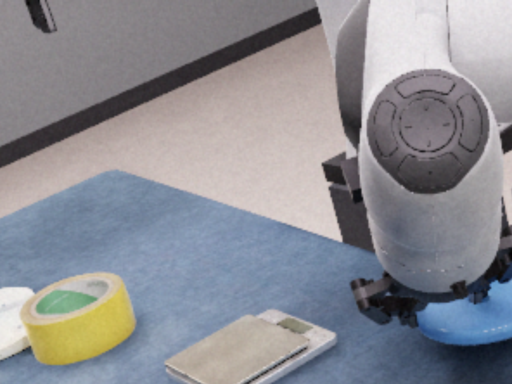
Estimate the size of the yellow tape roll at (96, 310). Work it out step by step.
Physical size ≈ 10.8 cm
Opposite edges: (26, 335), (130, 301)
Size in the image = √((130 − 26)² + (335 − 301)²) = 109 px
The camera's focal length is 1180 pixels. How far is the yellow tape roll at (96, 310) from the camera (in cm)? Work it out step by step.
Distance = focal length × physical size / size in the image = 1180 × 10.8 / 109 = 116.9 cm
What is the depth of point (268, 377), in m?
1.00
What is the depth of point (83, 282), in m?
1.22
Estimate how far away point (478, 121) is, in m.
0.66
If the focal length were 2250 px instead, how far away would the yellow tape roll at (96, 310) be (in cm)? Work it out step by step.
Distance = focal length × physical size / size in the image = 2250 × 10.8 / 109 = 222.9 cm
